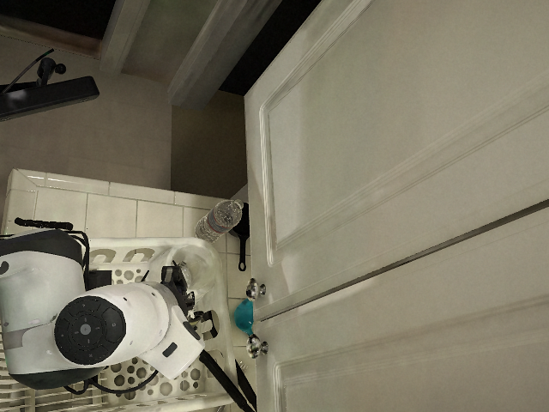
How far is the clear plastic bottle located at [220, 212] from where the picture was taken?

approx. 1129 millimetres

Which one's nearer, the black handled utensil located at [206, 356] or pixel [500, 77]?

pixel [500, 77]

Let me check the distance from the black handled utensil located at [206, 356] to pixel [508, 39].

approx. 843 millimetres

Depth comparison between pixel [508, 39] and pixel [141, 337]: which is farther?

pixel [141, 337]

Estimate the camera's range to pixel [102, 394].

approx. 1024 millimetres

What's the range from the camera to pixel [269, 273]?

approx. 710 millimetres

